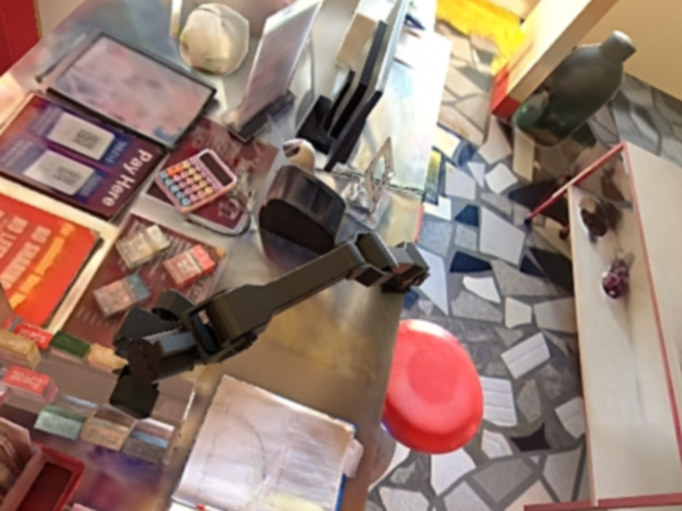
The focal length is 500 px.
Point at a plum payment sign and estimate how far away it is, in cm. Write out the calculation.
Pixel: (58, 161)
Endpoints: (4, 130), (139, 187)
Size in pixels = √((139 - 4)² + (187 - 130)²) = 147 px
True size ≈ 28.6 cm
Distance = focal length · true size / size in pixels = 500 · 28.6 / 147 = 97.3 cm
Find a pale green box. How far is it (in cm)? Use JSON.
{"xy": [65, 419], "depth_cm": 65.1}
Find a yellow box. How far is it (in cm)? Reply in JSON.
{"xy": [0, 343], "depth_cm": 70.9}
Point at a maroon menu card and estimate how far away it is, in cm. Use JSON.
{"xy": [213, 135], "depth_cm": 119.2}
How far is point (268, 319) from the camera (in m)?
0.648
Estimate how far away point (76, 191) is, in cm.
99.4
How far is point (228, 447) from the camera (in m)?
0.847
